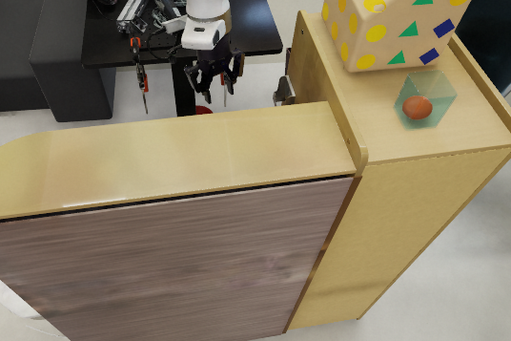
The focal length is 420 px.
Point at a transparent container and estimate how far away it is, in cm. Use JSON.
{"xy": [433, 110], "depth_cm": 66.2}
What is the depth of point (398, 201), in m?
0.786
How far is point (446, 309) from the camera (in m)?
1.525
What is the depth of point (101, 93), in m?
1.872
